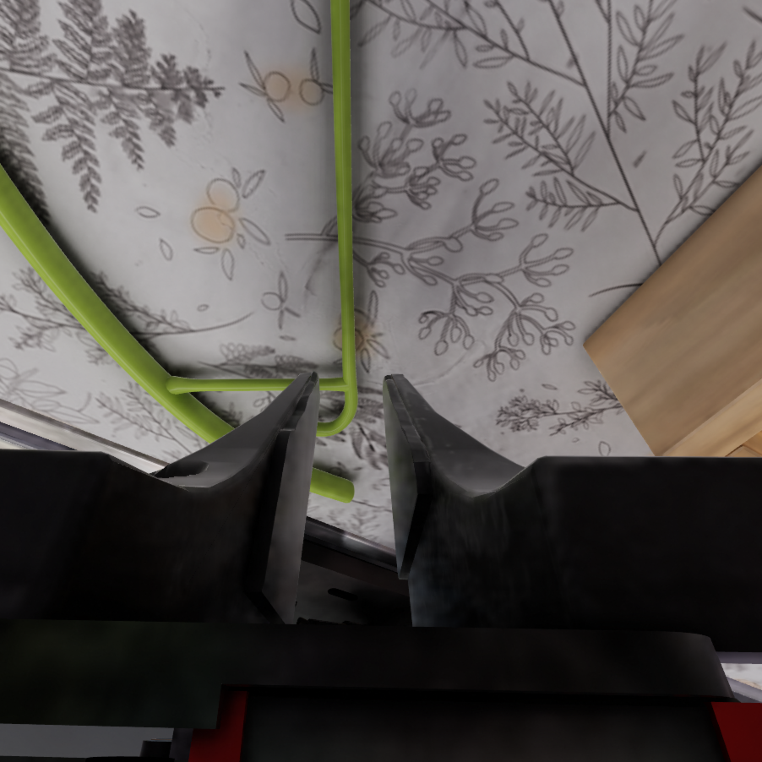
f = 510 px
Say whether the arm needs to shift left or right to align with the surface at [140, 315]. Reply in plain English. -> With the gripper as reference, the surface at [140, 315] sits to the left.
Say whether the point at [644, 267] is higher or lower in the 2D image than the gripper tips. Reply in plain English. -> In the 2D image, the point at [644, 267] appears higher than the gripper tips.
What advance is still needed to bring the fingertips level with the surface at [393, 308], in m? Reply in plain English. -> Projected onto the approach axis, the distance from the fingertips to the surface at [393, 308] comes to 0.030 metres.
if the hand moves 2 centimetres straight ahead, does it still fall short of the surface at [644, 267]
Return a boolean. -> true
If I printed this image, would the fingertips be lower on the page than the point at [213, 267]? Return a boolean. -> True.
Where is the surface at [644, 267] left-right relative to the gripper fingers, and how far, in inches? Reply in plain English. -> The sideways correction needed to align the end effector with the surface at [644, 267] is 3.6 inches to the right.
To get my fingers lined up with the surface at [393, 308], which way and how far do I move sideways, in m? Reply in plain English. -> I need to move sideways to line up with the surface at [393, 308], and the move is 0.013 metres to the right.
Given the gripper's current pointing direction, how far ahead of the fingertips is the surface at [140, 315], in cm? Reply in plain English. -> The forward offset of the surface at [140, 315] from the gripper's fingertips along the approach axis is 2.9 centimetres.
